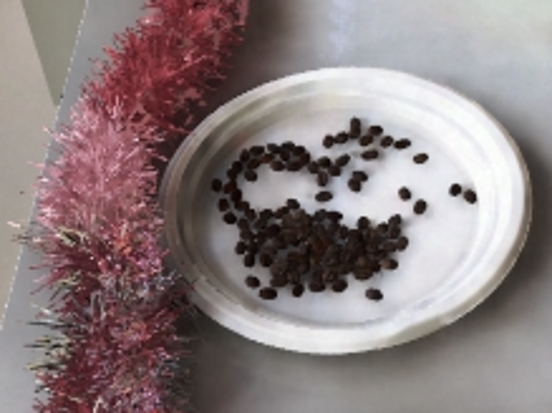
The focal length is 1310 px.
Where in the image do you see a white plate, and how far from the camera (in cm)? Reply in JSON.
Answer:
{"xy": [434, 268], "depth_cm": 76.3}

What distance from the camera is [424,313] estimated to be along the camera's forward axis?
0.718 m

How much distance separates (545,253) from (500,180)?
5.1 cm

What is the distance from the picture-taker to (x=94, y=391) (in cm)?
67.9

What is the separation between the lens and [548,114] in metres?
0.837

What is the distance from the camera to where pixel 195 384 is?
73.3cm

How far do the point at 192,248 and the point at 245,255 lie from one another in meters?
0.032

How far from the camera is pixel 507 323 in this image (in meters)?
0.738

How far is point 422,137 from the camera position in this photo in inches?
32.69

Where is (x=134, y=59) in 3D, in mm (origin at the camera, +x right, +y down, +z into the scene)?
(-92, -96, 848)

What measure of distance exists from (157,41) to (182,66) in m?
0.024

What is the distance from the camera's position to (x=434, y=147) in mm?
824

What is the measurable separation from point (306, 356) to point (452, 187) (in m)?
0.143

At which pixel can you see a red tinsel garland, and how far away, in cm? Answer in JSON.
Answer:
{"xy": [119, 298], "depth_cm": 71.1}

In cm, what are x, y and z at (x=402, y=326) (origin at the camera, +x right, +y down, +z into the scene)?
(6.8, 6.5, 71.5)

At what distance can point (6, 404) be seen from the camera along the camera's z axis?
2.420 ft
